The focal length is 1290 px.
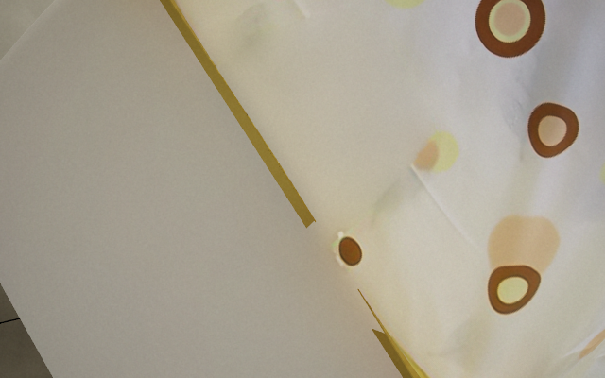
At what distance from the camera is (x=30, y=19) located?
3.16 metres

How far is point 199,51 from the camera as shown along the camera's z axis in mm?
2034

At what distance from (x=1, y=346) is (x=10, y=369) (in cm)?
4.9

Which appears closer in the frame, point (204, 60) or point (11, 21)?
point (204, 60)

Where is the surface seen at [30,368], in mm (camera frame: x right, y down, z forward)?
(-509, 335, 2416)

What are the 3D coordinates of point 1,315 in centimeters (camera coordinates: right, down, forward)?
(-57.1, 23.9, 244.8)

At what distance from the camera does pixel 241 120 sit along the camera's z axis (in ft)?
6.56

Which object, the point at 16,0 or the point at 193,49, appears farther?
the point at 16,0

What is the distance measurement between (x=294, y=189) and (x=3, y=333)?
0.77 m

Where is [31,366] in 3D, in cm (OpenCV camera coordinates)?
(-50.8, 33.3, 242.1)

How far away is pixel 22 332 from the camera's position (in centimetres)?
246.0

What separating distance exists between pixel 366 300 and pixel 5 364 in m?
0.81

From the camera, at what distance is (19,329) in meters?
2.46

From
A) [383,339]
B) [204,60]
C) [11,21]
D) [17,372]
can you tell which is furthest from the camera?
[11,21]

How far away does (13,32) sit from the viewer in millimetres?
3072

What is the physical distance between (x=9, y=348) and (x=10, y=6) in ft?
3.44

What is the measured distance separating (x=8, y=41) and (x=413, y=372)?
5.150ft

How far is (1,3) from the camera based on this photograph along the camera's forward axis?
3.11m

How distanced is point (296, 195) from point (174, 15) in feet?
1.18

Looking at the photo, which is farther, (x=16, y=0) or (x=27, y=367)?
(x=16, y=0)

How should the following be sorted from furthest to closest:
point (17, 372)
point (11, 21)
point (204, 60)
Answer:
1. point (11, 21)
2. point (17, 372)
3. point (204, 60)

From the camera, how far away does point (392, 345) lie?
187.5 cm

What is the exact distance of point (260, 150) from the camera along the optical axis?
1985mm
